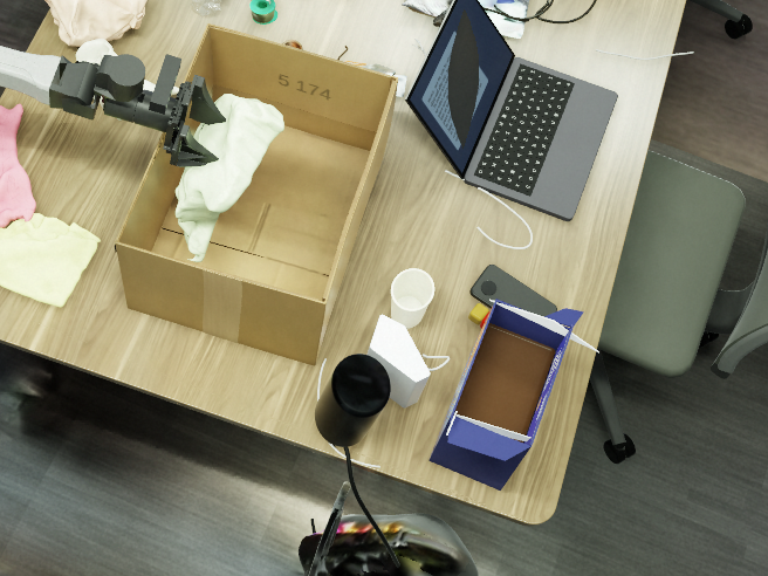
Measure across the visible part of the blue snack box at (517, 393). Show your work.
Actual size ≈ 31.2 cm
Endpoints: (484, 483), (548, 314)
Size in pixels = √((548 - 484)² + (483 - 314)²) = 181 px
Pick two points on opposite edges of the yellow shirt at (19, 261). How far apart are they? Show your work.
Actual size ≈ 15.2 cm
Endpoints: (5, 287), (46, 216)
Size in pixels = √((46 - 5)² + (287 - 216)²) = 82 px
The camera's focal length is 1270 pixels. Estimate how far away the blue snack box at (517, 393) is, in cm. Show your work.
Distance = focal length × actual size / size in pixels = 1270 × 31.2 / 181 = 218.9 cm
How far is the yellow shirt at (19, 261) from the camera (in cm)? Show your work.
Distance = focal length × actual size / size in pixels = 1270 × 15.2 / 82 = 235.4 cm
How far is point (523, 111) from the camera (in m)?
2.497
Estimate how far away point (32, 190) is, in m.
2.384
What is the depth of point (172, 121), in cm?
196.4
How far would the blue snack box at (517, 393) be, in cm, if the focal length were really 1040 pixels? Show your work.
Distance = focal length × actual size / size in pixels = 1040 × 31.2 / 181 = 179.3 cm
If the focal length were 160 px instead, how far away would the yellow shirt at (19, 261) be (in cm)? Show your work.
Distance = focal length × actual size / size in pixels = 160 × 15.2 / 82 = 29.7 cm
